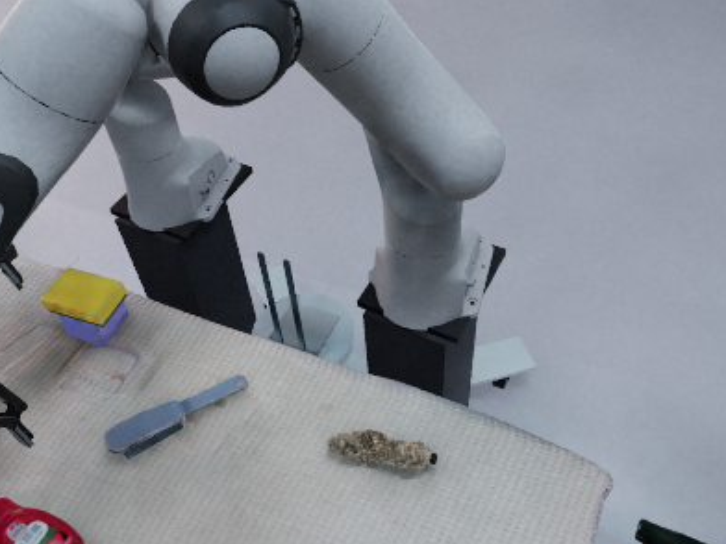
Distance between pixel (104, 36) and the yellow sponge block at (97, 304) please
roughly 55.9 cm
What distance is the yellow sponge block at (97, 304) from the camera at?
roughly 109.2 cm
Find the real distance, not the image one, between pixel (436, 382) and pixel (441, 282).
roughly 20.5 cm
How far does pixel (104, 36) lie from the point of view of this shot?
roughly 61.8 cm
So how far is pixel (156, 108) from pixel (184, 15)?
roughly 58.0 cm
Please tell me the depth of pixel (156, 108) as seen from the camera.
roughly 116.4 cm
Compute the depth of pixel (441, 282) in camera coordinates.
roughly 107.4 cm
